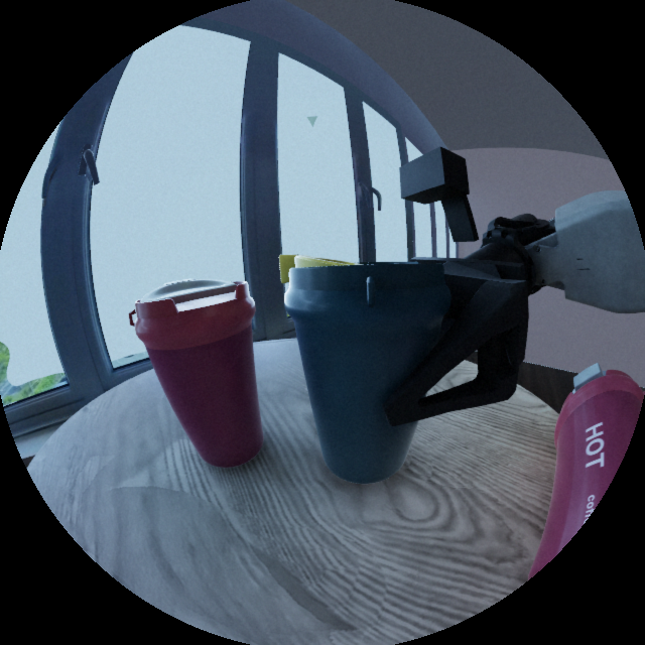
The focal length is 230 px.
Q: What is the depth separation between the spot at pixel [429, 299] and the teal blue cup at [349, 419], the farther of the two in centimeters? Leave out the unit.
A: 2.2
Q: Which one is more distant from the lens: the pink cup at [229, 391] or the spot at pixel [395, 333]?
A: pink cup at [229, 391]
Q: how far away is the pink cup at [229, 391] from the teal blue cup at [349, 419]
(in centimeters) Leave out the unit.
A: 7.5
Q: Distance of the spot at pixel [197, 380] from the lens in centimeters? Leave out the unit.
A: 11.4
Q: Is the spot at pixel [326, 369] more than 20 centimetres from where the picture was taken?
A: no
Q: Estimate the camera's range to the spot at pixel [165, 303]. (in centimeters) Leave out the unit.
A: 9.7
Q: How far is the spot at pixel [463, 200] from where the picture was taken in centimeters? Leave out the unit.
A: 11.0
